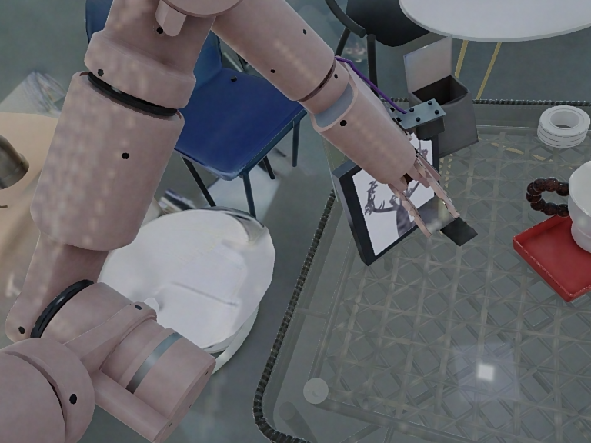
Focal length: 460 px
the white tape roll at pixel <563, 138> depth (from camera): 69 centimeters
the white cup at pixel <581, 221> observed depth: 55 centimeters
the spot at pixel <89, 300>/the spot at pixel <162, 63> closer to camera: the spot at pixel <162, 63>
the spot at pixel <250, 194> or the spot at pixel <148, 78> in front: the spot at pixel <148, 78>
the spot at pixel <77, 126> depth (from camera): 25 centimeters
